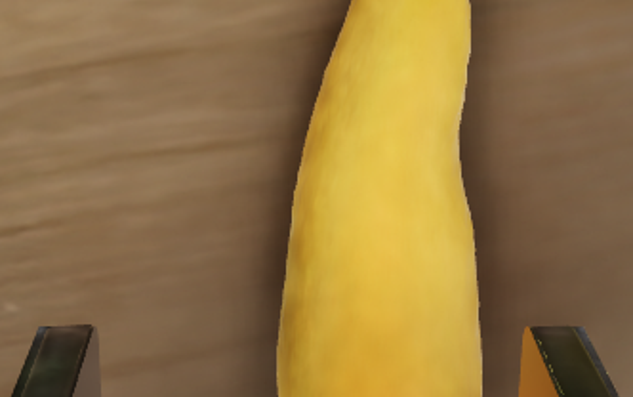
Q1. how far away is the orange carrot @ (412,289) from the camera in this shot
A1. 21.2 centimeters.

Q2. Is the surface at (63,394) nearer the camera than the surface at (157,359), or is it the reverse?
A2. The surface at (63,394), it seems.

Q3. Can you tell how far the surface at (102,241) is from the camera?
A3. It's roughly 24.0 centimeters from the lens.

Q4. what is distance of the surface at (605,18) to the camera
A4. Close to 22.5 centimeters.

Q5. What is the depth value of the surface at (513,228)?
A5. 24.0 centimeters, roughly.

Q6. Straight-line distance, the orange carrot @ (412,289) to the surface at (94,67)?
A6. Close to 7.5 centimeters.

